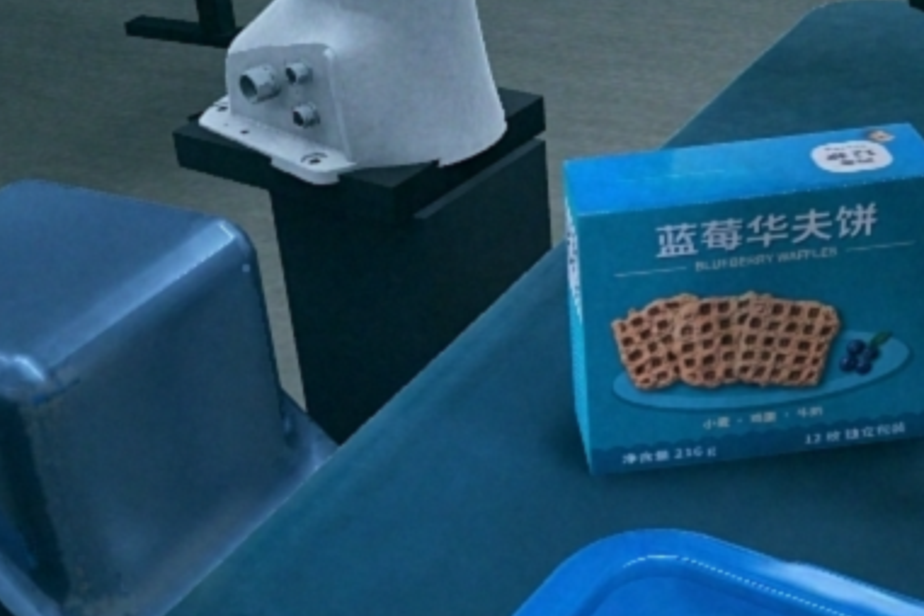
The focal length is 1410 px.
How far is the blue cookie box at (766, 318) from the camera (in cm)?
66.0
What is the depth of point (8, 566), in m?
0.79
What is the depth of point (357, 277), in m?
0.97
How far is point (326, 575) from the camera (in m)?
0.60
